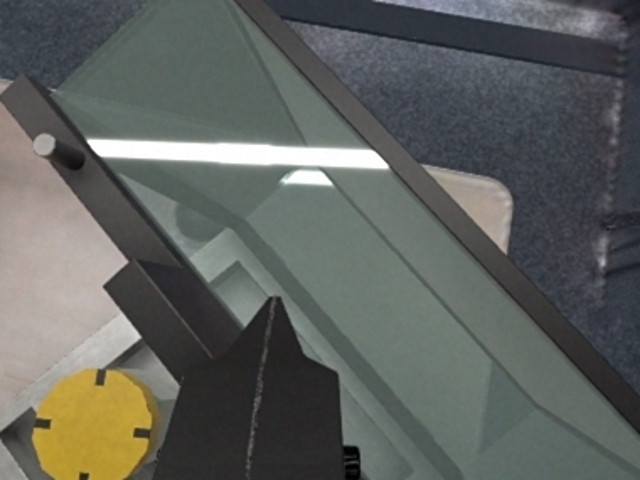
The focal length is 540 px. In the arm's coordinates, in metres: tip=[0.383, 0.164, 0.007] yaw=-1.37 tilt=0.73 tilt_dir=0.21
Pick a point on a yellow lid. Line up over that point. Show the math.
Yellow lid: at (86, 432)
Going straight down, the gripper lands at: (281, 308)
Gap right in the image ≈ -0.111 m
Gap up in the image ≈ -0.044 m
Image right, in the arm's axes = (cos(yaw), sin(yaw)) = (cos(-1.37), sin(-1.37)) = (0.199, -0.980)
Image up, in the arm's axes = (-sin(yaw), cos(yaw)) = (0.980, 0.199)
Move = gap right × image right + gap up × image up = -0.111 × (0.199, -0.980) + (-0.044) × (0.980, 0.199) = (-0.065, 0.100) m
New position = tip + move = (0.383, 0.164) + (-0.065, 0.100) = (0.318, 0.264) m
Length of the move = √((-0.065)² + 0.100²) = 0.119 m
Lined up to begin with (within 0.02 m)? 0.119 ≥ 0.02, so no
